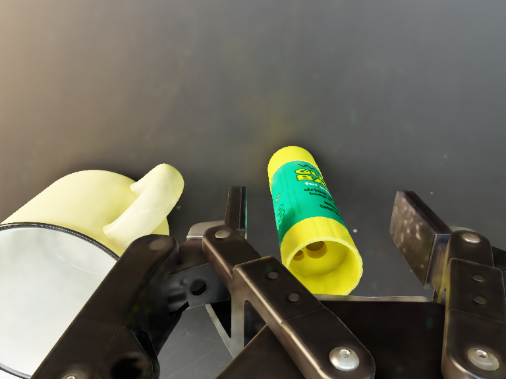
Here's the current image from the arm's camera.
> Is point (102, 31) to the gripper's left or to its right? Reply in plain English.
Should be left.
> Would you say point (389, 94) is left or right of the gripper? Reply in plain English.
right
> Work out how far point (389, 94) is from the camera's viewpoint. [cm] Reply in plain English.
Around 23.7 cm.
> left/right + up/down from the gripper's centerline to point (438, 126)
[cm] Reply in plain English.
8.8 cm right and 1.2 cm up in the gripper's frame.
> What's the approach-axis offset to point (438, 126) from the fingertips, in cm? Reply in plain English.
Looks like 8.4 cm.
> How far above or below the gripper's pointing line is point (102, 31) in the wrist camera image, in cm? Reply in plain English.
Moving 6.7 cm up aligns it.
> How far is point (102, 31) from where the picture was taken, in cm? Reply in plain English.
Depth: 22.1 cm.
